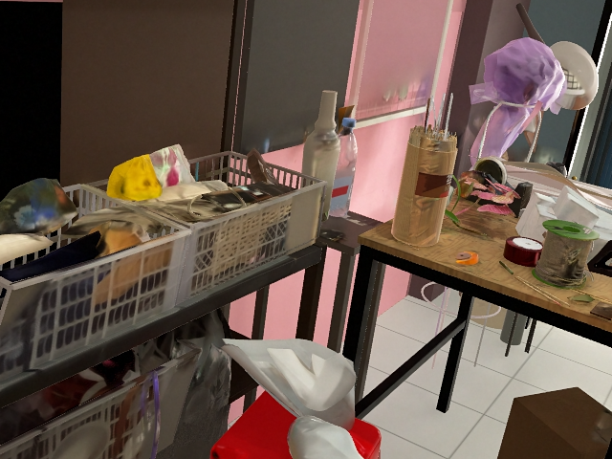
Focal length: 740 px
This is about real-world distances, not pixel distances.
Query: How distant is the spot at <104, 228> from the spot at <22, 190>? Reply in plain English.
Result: Just about 0.14 meters.
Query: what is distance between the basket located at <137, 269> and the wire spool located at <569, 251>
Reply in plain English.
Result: Close to 0.77 meters.
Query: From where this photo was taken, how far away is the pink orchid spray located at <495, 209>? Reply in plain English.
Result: That's 1.57 meters.
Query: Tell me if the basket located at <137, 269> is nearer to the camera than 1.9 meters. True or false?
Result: True
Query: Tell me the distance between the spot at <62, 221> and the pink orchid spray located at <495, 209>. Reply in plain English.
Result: I get 0.88 meters.
